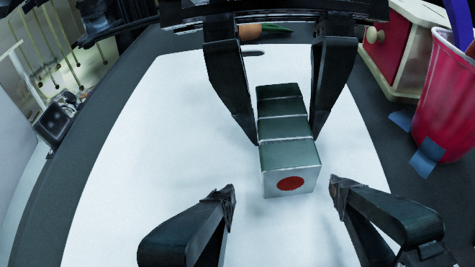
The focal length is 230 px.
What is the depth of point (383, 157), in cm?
19.0
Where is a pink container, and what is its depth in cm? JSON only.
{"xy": [448, 104], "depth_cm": 13.4}
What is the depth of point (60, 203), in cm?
16.4
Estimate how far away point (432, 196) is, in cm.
16.3
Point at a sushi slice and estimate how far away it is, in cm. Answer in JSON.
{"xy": [288, 170], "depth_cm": 13.4}
